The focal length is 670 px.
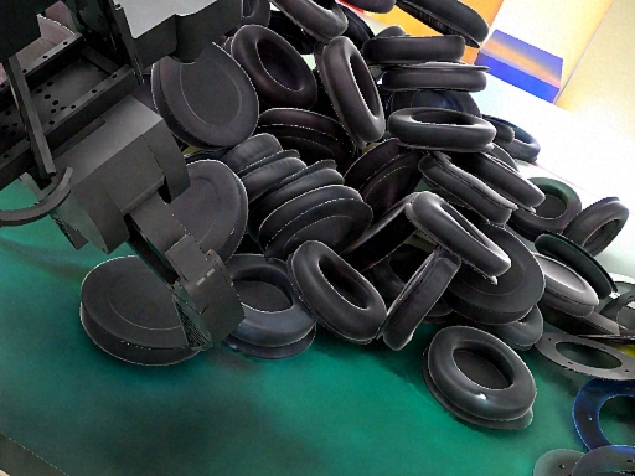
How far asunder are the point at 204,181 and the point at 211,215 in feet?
0.107

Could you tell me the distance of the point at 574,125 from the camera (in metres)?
1.289

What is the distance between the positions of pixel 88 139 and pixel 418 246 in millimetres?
426

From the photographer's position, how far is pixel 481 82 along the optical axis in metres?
0.583

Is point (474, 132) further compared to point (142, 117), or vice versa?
point (474, 132)

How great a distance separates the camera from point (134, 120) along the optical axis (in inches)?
12.18

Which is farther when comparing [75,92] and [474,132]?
[474,132]

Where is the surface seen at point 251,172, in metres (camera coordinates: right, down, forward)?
(-0.053, -0.052, 0.536)

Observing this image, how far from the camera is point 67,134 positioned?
298 mm

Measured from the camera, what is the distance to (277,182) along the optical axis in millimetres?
539

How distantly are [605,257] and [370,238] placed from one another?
1.384 ft

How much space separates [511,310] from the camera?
0.543m

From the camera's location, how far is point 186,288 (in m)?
0.332

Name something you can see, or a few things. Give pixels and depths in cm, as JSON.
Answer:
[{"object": "flat ring", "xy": [629, 370], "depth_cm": 57.4}, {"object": "black ring", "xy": [342, 306], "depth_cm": 49.5}]

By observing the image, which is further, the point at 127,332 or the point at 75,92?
the point at 127,332

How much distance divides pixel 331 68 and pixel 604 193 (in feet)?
2.100

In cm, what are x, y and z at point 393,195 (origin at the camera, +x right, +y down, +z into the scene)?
(7.1, -4.0, 62.2)

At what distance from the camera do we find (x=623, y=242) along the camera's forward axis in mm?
891
